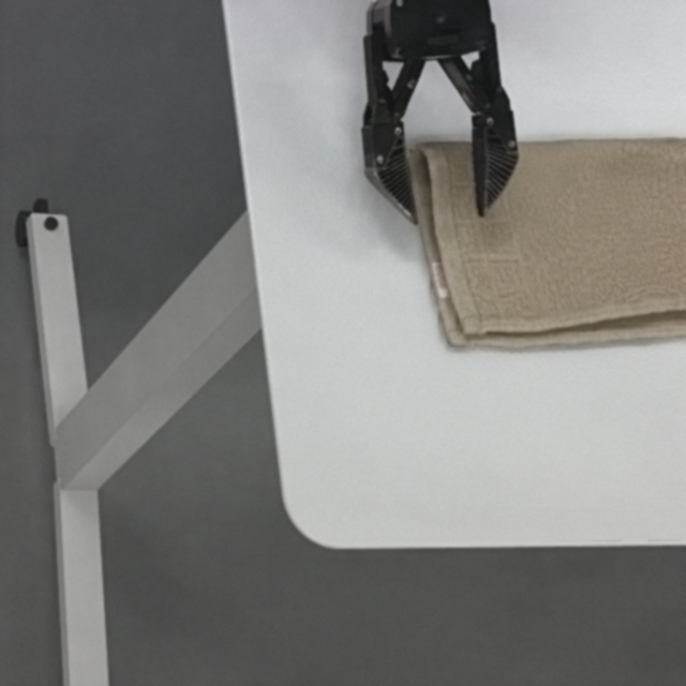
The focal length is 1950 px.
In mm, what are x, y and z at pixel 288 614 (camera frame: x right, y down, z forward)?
(-61, 308, 2206)

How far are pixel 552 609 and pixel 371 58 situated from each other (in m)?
1.098

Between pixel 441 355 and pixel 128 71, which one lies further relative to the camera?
pixel 128 71

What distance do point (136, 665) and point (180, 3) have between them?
84.7cm

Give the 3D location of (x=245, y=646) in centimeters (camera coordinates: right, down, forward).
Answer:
(-10.8, 33.9, 217.0)

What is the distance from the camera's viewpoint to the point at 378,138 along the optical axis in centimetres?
142.7

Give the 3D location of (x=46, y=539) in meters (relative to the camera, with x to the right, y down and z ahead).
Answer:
(-0.322, 0.214, 2.114)

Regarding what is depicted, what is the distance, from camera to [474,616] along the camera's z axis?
2.309m

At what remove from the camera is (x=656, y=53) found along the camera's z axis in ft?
5.461

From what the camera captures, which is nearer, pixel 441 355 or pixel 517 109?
pixel 441 355

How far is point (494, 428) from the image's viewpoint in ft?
4.753

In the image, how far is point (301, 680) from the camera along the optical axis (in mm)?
2184

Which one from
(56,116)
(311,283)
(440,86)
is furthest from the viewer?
(56,116)

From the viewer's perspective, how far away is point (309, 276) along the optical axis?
1430 millimetres

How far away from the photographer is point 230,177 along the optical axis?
238.6 cm

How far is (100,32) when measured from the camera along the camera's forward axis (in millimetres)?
2380

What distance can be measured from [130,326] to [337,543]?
94.1 cm

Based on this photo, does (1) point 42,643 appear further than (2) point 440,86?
Yes

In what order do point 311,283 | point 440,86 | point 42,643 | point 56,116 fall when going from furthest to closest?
point 56,116
point 42,643
point 440,86
point 311,283

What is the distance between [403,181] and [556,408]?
0.210 meters

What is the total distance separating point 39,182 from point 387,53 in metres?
0.904

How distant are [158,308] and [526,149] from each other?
836 mm

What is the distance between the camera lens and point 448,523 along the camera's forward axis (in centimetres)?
140.1
